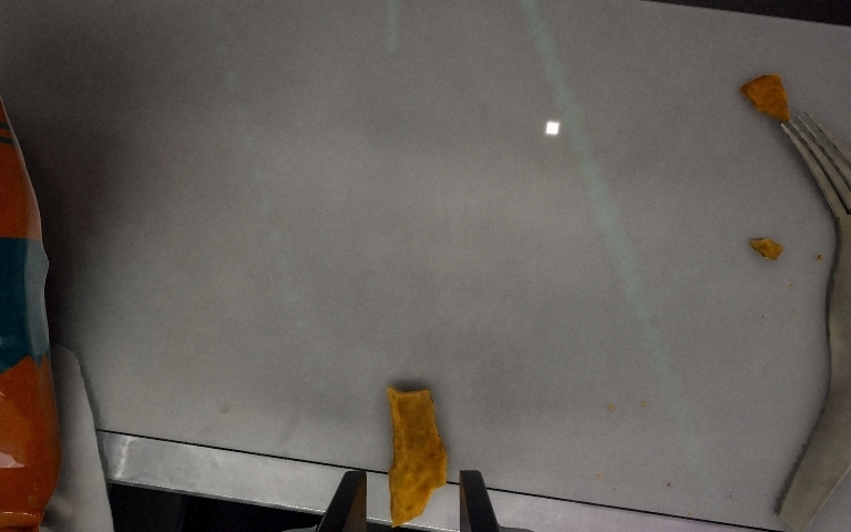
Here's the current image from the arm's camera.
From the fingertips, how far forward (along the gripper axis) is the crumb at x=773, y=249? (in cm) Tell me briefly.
About 1.8 cm.
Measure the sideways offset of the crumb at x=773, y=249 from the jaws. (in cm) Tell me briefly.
Approximately 14.0 cm right.
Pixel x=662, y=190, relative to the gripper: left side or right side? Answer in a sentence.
I'm going with right.
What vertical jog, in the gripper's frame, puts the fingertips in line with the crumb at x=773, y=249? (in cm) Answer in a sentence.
The TCP, moving up or down in the gripper frame to center on the crumb at x=773, y=249, needs to go 8.4 cm up.
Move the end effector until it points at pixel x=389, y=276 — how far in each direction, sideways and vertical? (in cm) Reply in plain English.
1.0 cm left and 7.3 cm up to line up with pixel x=389, y=276.
